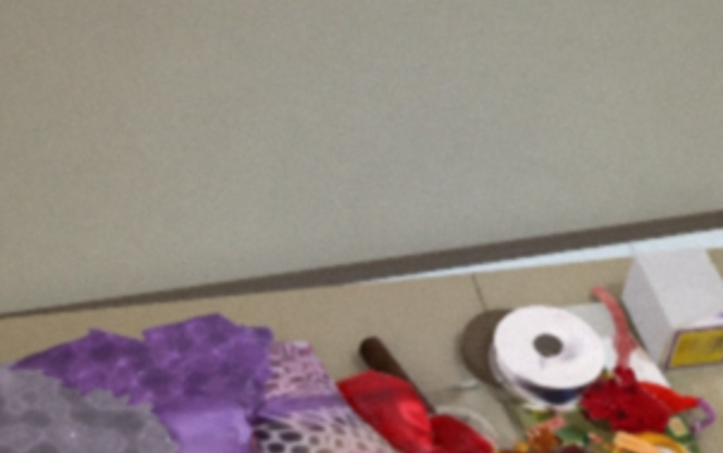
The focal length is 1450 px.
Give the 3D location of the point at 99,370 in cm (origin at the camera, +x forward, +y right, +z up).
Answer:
(134.7, -24.4, -13.4)

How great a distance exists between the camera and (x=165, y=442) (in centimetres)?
129.2

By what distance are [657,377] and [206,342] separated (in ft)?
1.579

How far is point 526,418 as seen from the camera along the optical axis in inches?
57.36

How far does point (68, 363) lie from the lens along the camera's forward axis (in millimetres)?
1353

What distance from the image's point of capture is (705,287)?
1526 mm

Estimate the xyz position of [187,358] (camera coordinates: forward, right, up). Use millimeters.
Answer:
(1350, -162, -124)

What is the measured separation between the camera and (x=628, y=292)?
157.9 cm

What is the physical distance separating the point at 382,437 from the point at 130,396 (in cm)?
24.4

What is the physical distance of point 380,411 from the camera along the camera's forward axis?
4.572 feet

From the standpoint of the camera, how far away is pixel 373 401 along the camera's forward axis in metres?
1.401

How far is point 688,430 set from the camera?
4.803 ft
